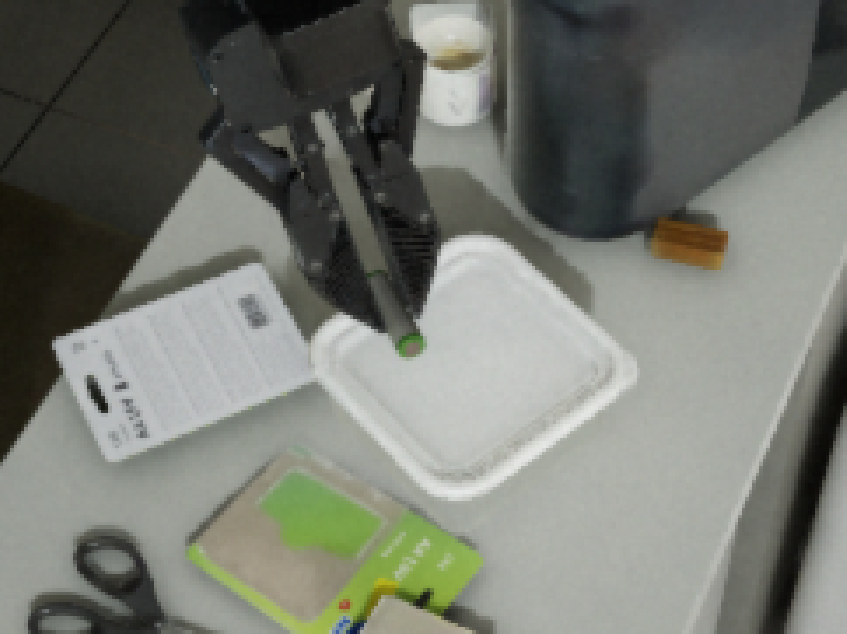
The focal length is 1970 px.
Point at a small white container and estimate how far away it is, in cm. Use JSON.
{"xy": [453, 96], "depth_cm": 108.2}
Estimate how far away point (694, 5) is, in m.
0.935
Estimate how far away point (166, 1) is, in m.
2.619
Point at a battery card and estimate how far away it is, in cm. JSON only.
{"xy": [320, 548], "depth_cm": 94.6}
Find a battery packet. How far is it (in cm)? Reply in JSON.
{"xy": [162, 369], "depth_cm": 99.3}
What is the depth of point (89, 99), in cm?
252.2
